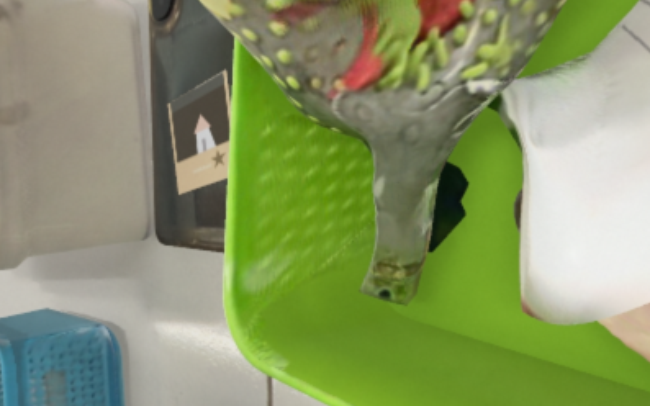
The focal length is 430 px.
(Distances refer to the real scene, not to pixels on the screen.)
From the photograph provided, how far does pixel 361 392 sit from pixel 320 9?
75mm

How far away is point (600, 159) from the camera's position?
0.232 ft

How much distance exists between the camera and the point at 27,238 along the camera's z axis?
0.231 m

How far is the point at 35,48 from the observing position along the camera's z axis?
0.248 meters

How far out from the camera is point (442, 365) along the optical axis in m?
0.095

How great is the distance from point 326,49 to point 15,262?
210 millimetres

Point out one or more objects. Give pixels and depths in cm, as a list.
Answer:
- grey forked model [382, 20]: 9.5 cm
- blue plastic basket [10, 401]: 27.7 cm

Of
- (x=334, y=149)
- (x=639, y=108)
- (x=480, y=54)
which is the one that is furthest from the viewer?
(x=334, y=149)

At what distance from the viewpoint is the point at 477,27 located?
0.093 metres

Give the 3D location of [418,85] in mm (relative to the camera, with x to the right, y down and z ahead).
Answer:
(22, -26, 96)

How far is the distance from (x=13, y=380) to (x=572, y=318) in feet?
1.043

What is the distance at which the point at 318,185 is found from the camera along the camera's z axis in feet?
0.403

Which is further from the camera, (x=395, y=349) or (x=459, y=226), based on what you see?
(x=459, y=226)

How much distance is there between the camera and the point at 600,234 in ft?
0.205

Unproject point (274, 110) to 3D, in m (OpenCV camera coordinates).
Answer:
(-0.011, -0.022, 0.109)

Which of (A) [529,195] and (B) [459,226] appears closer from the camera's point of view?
(A) [529,195]

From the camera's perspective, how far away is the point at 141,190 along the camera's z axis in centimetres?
27.7
